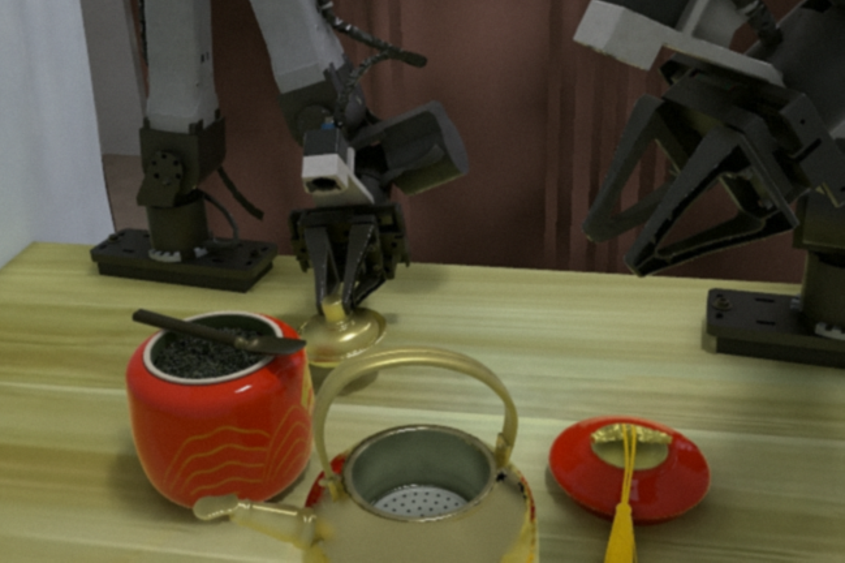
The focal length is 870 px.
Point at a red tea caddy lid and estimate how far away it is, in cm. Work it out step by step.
Location: (604, 465)
Opposite edges: (580, 507), (691, 441)
Size in the image = √((691 − 580)² + (507 − 441)²) = 129 px
Actual size ≈ 8.9 cm
Distance from the camera = focal length × actual size ÷ size in the image = 870 × 8.9 ÷ 129 = 60.0 cm
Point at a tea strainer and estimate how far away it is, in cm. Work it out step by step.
Location: (438, 484)
Opposite edges: (345, 473), (495, 473)
Size in the image = 495 − 345 = 150 px
Actual size ≈ 7.8 cm
Distance from the camera = focal length × actual size ÷ size in the image = 870 × 7.8 ÷ 150 = 45.2 cm
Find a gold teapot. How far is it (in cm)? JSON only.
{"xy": [350, 531], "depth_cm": 42.9}
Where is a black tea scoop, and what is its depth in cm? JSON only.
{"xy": [228, 339], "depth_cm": 58.6}
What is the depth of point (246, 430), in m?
0.554
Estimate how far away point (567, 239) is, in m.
1.892
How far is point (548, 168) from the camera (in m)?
1.873
